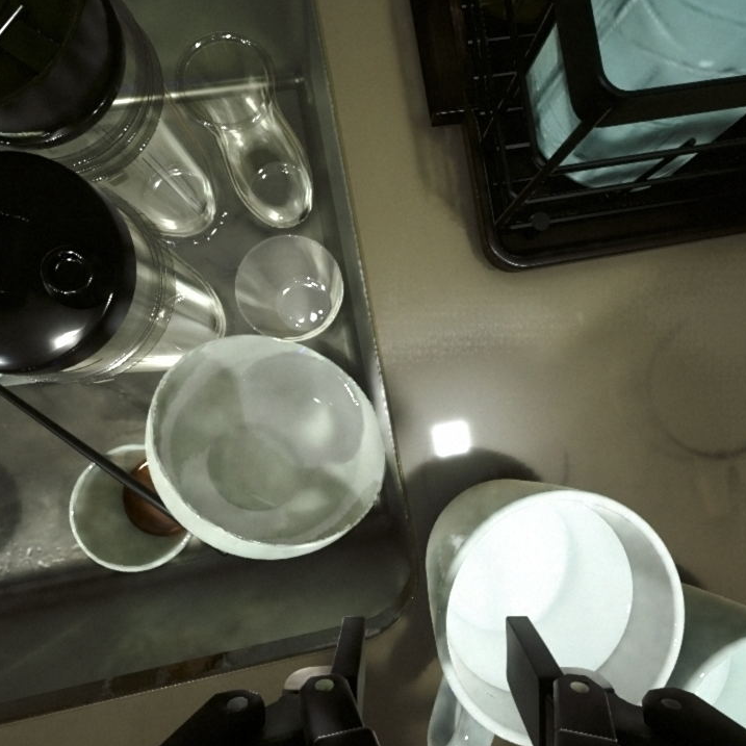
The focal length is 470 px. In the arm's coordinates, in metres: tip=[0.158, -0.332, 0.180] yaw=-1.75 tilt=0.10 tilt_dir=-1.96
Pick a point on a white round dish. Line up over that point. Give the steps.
White round dish: at (240, 462)
Where the gripper would land: (382, 489)
Error right in the image ≈ -0.110 m
Error up in the image ≈ 0.031 m
Image right, in the arm's axes = (cos(yaw), sin(yaw)) = (cos(-1.75), sin(-1.75)) = (-0.178, -0.984)
Image up, in the arm's axes = (-sin(yaw), cos(yaw)) = (0.984, -0.178)
Move = error right × image right + error up × image up = -0.110 × (-0.178, -0.984) + 0.031 × (0.984, -0.178) = (0.050, 0.103) m
New position = tip + move = (0.158, -0.332) + (0.050, 0.103) = (0.208, -0.229) m
Length of the move = √(0.050² + 0.103²) = 0.114 m
Lined up before moving (within 0.02 m)? 0.114 ≥ 0.02, so no
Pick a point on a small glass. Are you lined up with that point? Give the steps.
Small glass: at (289, 279)
Where the gripper would land: (382, 489)
Error right in the image ≈ -0.078 m
Error up in the image ≈ 0.178 m
Image right, in the arm's axes = (cos(yaw), sin(yaw)) = (cos(-1.75), sin(-1.75)) = (-0.178, -0.984)
Image up, in the arm's axes = (-sin(yaw), cos(yaw)) = (0.984, -0.178)
Move = error right × image right + error up × image up = -0.078 × (-0.178, -0.984) + 0.178 × (0.984, -0.178) = (0.189, 0.045) m
New position = tip + move = (0.158, -0.332) + (0.189, 0.045) = (0.347, -0.287) m
Length of the move = √(0.189² + 0.045²) = 0.194 m
Lined up (within 0.02 m)? 0.194 ≥ 0.02, so no
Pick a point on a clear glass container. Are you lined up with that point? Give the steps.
Clear glass container: at (272, 160)
Where the gripper would land: (382, 489)
Error right in the image ≈ -0.078 m
Error up in the image ≈ 0.232 m
Image right, in the arm's axes = (cos(yaw), sin(yaw)) = (cos(-1.75), sin(-1.75)) = (-0.178, -0.984)
Image up, in the arm's axes = (-sin(yaw), cos(yaw)) = (0.984, -0.178)
Move = error right × image right + error up × image up = -0.078 × (-0.178, -0.984) + 0.232 × (0.984, -0.178) = (0.242, 0.035) m
New position = tip + move = (0.158, -0.332) + (0.242, 0.035) = (0.400, -0.297) m
Length of the move = √(0.242² + 0.035²) = 0.245 m
Lined up (within 0.02 m)? 0.245 ≥ 0.02, so no
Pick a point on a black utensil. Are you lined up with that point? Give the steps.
Black utensil: at (97, 457)
Where the gripper would land: (382, 489)
Error right in the image ≈ -0.201 m
Error up in the image ≈ 0.040 m
Image right, in the arm's axes = (cos(yaw), sin(yaw)) = (cos(-1.75), sin(-1.75)) = (-0.178, -0.984)
Image up, in the arm's axes = (-sin(yaw), cos(yaw)) = (0.984, -0.178)
Move = error right × image right + error up × image up = -0.201 × (-0.178, -0.984) + 0.040 × (0.984, -0.178) = (0.075, 0.191) m
New position = tip + move = (0.158, -0.332) + (0.075, 0.191) = (0.233, -0.141) m
Length of the move = √(0.075² + 0.191²) = 0.205 m
Lined up (within 0.02 m)? 0.205 ≥ 0.02, so no
